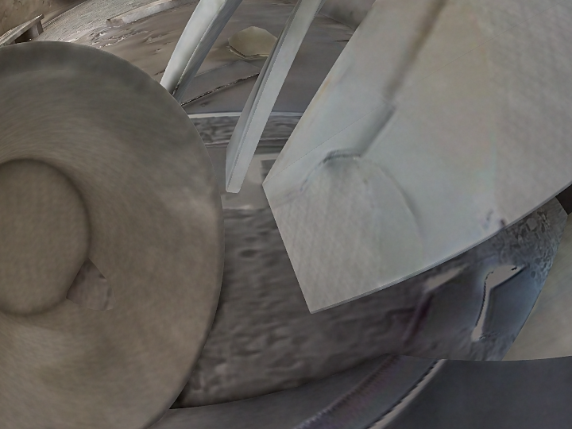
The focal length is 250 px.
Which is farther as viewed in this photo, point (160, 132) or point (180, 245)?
point (180, 245)

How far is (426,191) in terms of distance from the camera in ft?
0.46

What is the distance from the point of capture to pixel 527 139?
0.09 metres

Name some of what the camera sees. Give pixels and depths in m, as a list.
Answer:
- pale lath (235, 152): 0.225 m
- long grey strip (211, 83): 0.364 m
- long pale batten (221, 9): 0.132 m

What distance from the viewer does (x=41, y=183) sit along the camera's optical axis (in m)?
0.15

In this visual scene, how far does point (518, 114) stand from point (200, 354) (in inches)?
10.88

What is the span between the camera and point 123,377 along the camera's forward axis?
0.471 feet

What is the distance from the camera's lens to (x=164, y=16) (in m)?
0.56

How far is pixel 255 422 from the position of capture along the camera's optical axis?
0.436 feet

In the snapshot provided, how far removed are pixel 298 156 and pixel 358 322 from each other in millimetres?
164

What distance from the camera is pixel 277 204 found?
253mm

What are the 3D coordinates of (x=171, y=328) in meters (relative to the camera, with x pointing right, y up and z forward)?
(-0.095, -0.096, 0.184)

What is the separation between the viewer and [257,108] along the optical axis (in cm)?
18.3

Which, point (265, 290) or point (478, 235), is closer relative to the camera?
point (478, 235)

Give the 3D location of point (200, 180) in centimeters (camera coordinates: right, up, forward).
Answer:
(-5.8, 2.3, 16.6)

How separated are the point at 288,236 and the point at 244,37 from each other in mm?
446

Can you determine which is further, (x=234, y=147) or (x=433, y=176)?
(x=234, y=147)

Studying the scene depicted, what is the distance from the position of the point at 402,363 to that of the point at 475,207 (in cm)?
13.8
